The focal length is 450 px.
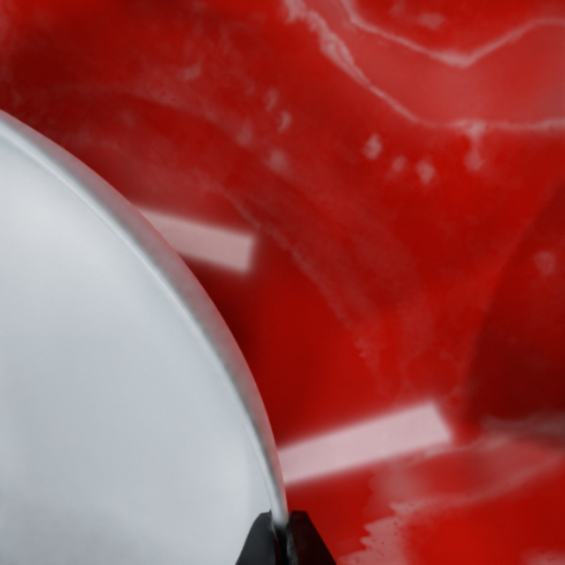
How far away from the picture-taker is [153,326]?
9.6 centimetres

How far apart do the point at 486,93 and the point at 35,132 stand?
85 mm

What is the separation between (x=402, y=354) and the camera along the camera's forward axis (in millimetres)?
116

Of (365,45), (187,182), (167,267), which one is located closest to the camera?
(167,267)

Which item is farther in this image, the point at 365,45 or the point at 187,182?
the point at 187,182

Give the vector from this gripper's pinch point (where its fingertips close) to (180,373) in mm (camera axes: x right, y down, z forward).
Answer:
(-22, -30, 8)

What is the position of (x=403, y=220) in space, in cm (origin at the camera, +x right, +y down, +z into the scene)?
(2.8, -1.4, 10.5)

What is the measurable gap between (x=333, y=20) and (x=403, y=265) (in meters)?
0.055

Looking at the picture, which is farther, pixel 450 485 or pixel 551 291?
pixel 450 485

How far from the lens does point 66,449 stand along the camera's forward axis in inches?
4.68

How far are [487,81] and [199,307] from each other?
73 mm

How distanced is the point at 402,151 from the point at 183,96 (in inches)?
2.11

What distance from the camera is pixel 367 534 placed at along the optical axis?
0.140 metres

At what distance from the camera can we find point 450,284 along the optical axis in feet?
0.351

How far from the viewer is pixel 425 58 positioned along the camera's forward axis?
93 millimetres

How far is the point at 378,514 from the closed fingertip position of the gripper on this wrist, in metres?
0.057

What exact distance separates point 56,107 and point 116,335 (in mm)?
65

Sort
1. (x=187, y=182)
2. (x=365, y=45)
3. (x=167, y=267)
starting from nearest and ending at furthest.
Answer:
(x=167, y=267) → (x=365, y=45) → (x=187, y=182)

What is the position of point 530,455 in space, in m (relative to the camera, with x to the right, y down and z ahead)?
(0.063, 0.044, 0.116)

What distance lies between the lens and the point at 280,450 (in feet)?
0.453

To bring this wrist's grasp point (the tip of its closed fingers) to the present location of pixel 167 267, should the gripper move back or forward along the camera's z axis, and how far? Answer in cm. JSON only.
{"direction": "back", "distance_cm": 2.0}

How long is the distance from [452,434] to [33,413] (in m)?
0.110

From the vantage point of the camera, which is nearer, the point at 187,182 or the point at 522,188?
the point at 522,188

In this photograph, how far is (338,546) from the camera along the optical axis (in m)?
0.145

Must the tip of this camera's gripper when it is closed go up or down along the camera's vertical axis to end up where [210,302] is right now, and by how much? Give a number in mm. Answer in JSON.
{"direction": "up", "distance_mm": 46}

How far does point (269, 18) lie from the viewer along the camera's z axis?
9.8 cm

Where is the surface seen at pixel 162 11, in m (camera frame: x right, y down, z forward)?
(-0.027, -0.062, 0.104)
